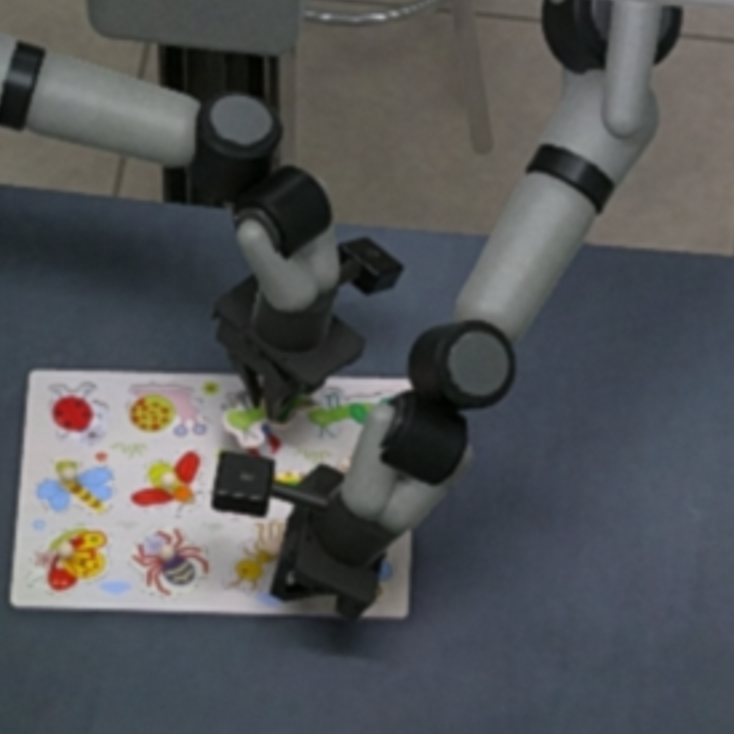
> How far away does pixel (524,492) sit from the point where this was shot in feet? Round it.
14 feet
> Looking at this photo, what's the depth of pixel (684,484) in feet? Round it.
14 feet
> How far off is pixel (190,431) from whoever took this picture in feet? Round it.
14 feet
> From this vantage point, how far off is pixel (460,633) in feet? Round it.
13 feet
